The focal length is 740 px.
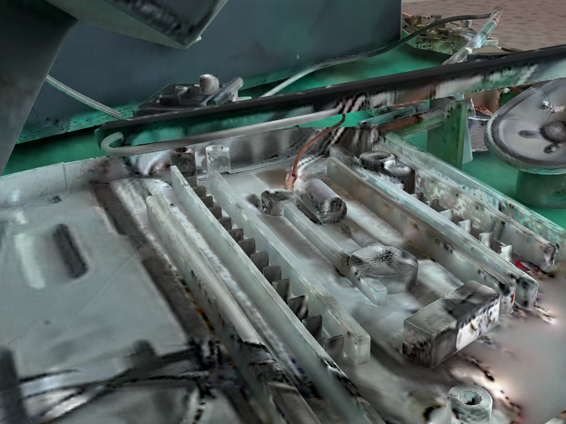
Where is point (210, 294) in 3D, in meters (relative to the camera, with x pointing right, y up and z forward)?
(-0.024, -0.028, 0.250)

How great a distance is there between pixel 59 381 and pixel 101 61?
0.29 metres

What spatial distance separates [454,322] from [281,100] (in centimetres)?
19.0

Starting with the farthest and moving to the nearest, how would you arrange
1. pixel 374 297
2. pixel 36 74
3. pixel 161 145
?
1. pixel 161 145
2. pixel 374 297
3. pixel 36 74

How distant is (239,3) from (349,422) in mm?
386

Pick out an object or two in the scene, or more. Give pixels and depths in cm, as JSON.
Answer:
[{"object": "grey cable", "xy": [106, 111], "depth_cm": 43.1}, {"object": "long black bar", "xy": [519, 70], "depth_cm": 34.7}]

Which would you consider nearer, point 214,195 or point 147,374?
point 147,374

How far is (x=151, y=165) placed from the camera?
0.37m

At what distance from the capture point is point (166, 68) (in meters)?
0.51

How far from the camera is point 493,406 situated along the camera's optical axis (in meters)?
0.21

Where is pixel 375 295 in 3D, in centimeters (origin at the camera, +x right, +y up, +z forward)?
(3.3, -2.9, 26.1)

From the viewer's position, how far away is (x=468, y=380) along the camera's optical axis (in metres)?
0.22

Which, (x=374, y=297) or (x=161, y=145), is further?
(x=161, y=145)

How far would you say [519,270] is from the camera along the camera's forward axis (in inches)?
10.43

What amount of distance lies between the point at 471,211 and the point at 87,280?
162 mm

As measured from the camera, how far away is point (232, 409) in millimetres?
215

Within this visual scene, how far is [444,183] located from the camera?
1.092 ft

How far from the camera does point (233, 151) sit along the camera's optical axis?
0.39 metres
